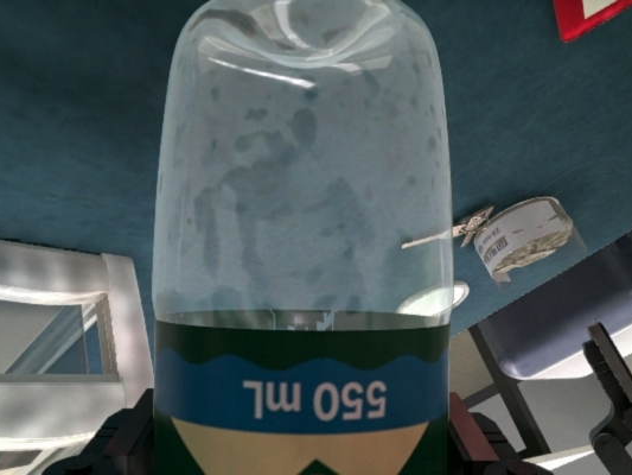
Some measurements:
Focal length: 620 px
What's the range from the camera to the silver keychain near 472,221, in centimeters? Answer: 36.6 centimeters
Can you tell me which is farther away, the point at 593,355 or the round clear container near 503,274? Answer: the round clear container near 503,274
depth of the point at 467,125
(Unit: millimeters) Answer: 293 millimeters
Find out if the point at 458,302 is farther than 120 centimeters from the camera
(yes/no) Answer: no
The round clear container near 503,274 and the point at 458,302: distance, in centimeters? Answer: 11.5 centimeters
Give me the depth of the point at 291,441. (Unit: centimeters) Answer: 10.7 centimeters
